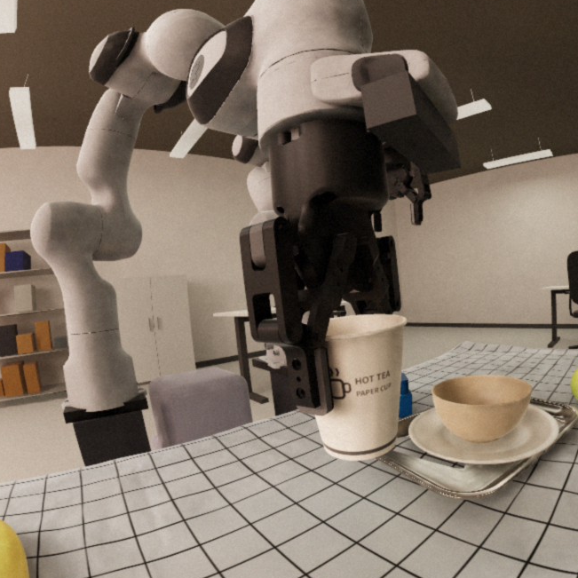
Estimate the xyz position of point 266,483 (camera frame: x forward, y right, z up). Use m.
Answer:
(0.296, -0.028, -0.193)

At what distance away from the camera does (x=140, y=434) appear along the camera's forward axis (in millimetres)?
553

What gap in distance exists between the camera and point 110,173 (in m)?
0.55

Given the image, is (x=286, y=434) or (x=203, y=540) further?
(x=286, y=434)

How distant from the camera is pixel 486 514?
185 mm

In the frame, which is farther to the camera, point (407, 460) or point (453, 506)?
point (407, 460)

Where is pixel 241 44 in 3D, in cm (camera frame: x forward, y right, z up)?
(20.1, -4.3, 18.0)

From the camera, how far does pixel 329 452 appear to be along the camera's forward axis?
0.20 m

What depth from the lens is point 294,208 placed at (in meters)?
0.18

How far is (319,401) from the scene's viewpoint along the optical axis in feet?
0.56

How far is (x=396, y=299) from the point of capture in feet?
0.81

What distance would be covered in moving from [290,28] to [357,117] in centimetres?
8.2

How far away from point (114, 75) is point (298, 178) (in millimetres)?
511

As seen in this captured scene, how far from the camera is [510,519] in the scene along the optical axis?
0.554 ft

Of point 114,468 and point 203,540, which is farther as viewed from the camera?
point 114,468

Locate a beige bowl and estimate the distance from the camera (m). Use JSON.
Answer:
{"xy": [491, 413], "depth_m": 0.263}

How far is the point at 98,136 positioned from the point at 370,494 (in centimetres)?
69.0

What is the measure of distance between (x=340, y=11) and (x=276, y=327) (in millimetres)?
207
